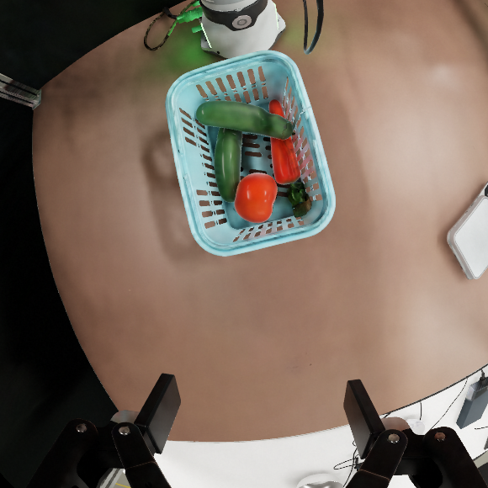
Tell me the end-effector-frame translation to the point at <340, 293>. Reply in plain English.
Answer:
The TCP reaches the point at <340, 293> after a tool-frame translation of 14.7cm right, 8.3cm down and 35.8cm forward.
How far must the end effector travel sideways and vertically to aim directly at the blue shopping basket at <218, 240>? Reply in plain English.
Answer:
Pointing the fingers straight at the blue shopping basket calls for a shift of 6.8cm left and 4.3cm up.
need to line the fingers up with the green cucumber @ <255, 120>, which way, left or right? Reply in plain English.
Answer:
Relative to my fingers, the green cucumber @ <255, 120> is on my left.
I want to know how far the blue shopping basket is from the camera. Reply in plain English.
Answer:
The blue shopping basket sits 35.7cm from the camera.
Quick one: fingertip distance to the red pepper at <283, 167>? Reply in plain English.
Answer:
The separation between the fingertips and the red pepper measures 35.2cm.
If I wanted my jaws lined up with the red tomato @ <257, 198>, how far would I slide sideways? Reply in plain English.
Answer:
The left/right displacement of the red tomato @ <257, 198> relative to the tool tip is 1.4cm left.
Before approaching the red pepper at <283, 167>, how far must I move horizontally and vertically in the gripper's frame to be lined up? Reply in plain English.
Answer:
To center the red pepper at <283, 167> on the tool axis, the gripper moves 2.8cm right and 15.5cm up.
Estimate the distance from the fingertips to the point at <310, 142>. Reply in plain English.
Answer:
Measured at the fingertips, my distance to the point at <310, 142> is 29.0cm.
